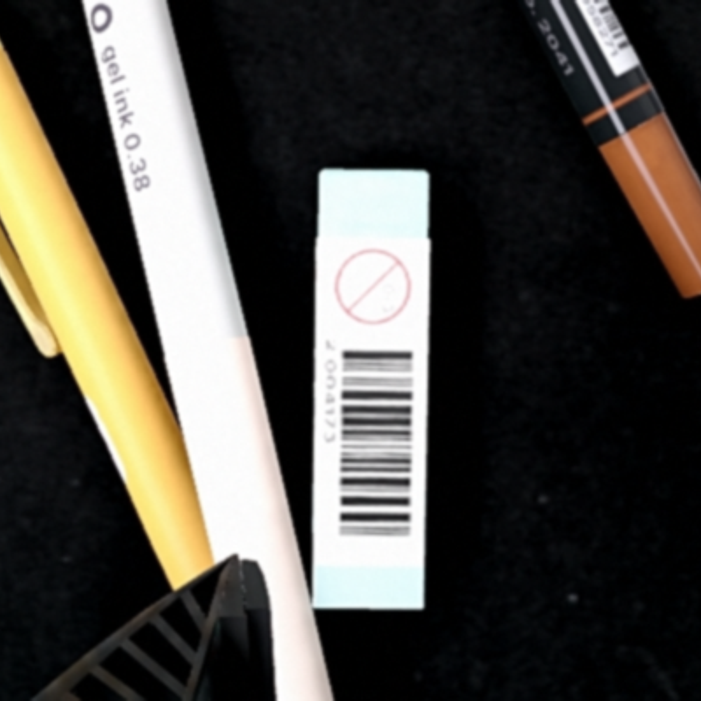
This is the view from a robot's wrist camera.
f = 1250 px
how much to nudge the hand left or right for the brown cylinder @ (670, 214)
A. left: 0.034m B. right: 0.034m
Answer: B. right: 0.034m
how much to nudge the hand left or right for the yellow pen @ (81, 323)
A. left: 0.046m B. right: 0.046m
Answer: A. left: 0.046m
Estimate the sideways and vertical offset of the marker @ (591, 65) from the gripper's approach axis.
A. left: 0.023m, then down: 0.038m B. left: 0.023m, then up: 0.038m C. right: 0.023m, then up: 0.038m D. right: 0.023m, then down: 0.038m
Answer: C. right: 0.023m, then up: 0.038m
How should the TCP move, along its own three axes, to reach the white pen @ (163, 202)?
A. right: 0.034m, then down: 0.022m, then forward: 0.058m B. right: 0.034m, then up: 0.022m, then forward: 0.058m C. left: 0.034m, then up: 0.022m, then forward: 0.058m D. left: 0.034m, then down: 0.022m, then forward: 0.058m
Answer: C. left: 0.034m, then up: 0.022m, then forward: 0.058m
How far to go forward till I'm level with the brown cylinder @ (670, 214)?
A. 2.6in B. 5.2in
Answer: A. 2.6in
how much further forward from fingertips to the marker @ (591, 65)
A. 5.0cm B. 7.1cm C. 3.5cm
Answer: B. 7.1cm
